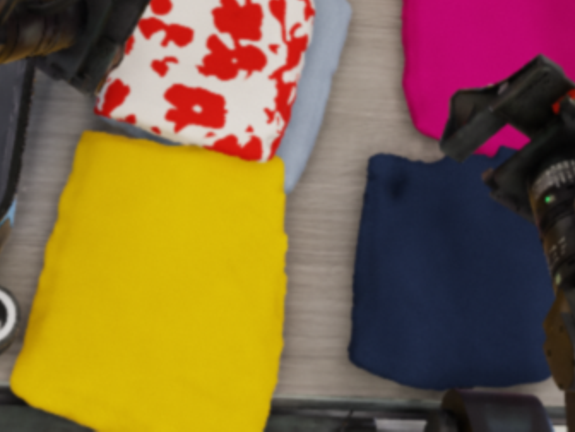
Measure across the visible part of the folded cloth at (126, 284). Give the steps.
Actual size ≈ 21.8 cm
Edges: (41, 273), (284, 305)
Apparent size = √((284 - 41)² + (305 - 273)²) = 245 px
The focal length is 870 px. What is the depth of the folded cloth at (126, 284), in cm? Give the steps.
Distance from the camera = focal length · actual size / apparent size = 870 · 21.8 / 245 = 77.4 cm
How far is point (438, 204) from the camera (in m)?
0.85
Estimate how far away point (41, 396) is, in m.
0.71
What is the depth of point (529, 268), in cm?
83.6
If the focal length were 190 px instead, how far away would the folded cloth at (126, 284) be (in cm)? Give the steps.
Distance from the camera = focal length · actual size / apparent size = 190 · 21.8 / 245 = 16.9 cm
